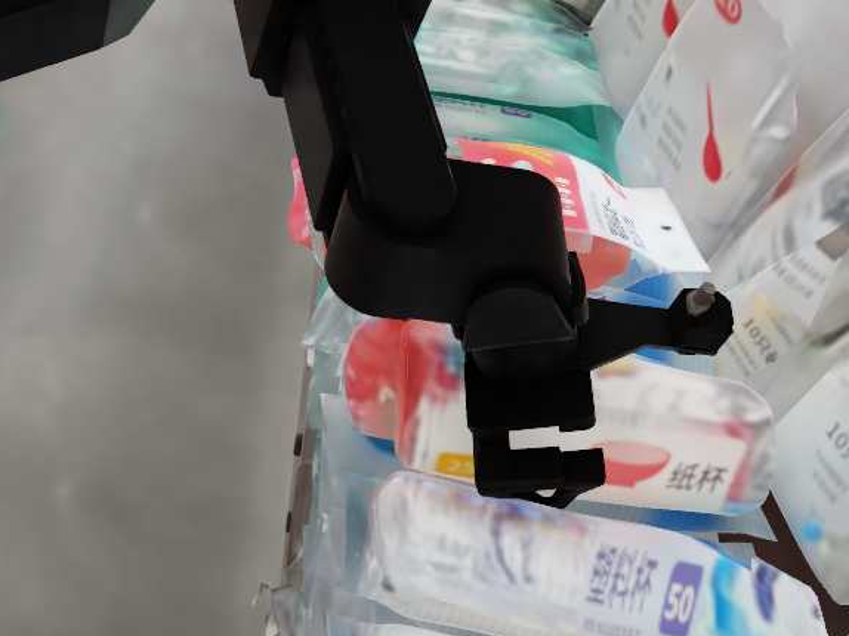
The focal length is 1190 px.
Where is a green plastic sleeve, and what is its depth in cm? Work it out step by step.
Position in the image: (493, 74)
Edges: (508, 101), (517, 43)
Span in the image = √((517 − 508)² + (101 − 43)²) = 59 px
True span ≈ 6.5 cm
Distance = focal length × true span ÷ span in the image = 1190 × 6.5 ÷ 59 = 131.1 cm
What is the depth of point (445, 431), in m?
0.675
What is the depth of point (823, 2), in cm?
107.4
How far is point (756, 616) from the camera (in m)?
0.636
